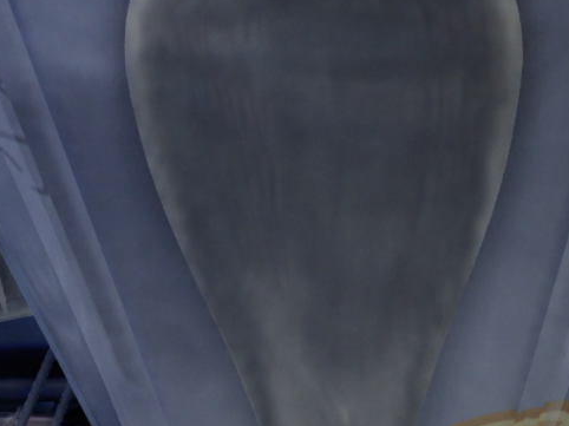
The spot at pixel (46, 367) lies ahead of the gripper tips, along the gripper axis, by seventeen centimetres.
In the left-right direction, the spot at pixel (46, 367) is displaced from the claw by seventeen centimetres left.
